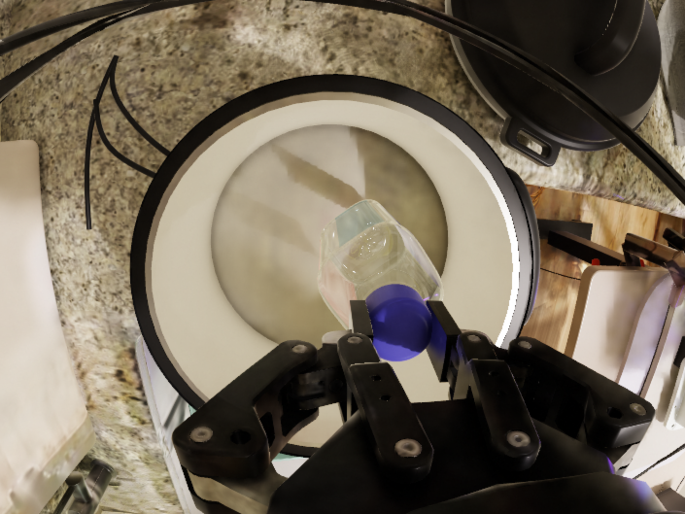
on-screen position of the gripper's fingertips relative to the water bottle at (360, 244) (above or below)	Below.
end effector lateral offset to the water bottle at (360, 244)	0.5 inches to the left.
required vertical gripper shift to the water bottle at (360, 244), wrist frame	1.1 inches up.
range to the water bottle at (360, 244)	7.6 inches.
